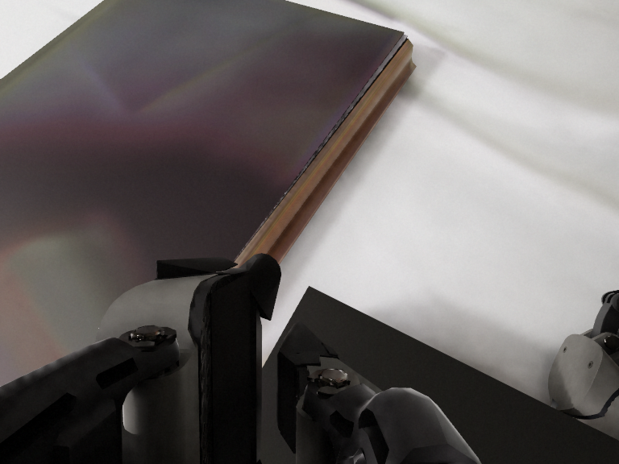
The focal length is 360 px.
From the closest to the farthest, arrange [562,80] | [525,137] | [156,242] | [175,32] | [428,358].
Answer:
[428,358] → [156,242] → [525,137] → [562,80] → [175,32]

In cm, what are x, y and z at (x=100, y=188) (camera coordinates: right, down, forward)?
(-18.9, -4.0, 32.5)

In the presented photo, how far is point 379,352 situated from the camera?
21.1 cm

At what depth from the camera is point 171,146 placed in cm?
34.0

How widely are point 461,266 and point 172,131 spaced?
11.47 inches

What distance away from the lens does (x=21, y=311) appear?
10.88 inches

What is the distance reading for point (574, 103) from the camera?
1.185 ft

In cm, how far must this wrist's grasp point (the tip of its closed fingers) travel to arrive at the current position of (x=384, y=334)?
11.7

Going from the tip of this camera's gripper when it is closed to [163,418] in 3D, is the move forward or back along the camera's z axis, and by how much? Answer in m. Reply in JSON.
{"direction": "back", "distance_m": 0.057}

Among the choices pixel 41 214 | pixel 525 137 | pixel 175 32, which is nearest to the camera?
pixel 41 214

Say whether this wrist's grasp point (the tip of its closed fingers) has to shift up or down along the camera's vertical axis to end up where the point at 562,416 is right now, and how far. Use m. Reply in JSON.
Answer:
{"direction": "down", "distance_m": 0.059}

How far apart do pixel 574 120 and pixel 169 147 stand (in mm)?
393

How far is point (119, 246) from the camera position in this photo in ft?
0.964

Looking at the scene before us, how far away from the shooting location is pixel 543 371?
0.834 feet

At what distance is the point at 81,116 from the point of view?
372 mm

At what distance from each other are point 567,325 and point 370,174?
200mm

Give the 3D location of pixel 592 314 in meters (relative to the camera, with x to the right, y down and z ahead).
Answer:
(0.212, 0.062, 0.268)

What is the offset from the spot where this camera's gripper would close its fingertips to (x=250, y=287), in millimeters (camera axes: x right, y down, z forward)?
(-6, -23, -26)

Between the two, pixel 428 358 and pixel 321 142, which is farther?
pixel 321 142

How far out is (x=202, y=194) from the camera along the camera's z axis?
0.309 metres

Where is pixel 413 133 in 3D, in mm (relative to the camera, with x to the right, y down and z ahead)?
(105, -101, 366)

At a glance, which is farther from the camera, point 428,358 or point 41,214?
point 41,214

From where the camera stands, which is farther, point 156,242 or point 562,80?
point 562,80

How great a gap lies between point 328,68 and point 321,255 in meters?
0.194

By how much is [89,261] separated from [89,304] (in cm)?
3.7

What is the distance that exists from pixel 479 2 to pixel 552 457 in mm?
492

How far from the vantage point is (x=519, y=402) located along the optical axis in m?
0.192
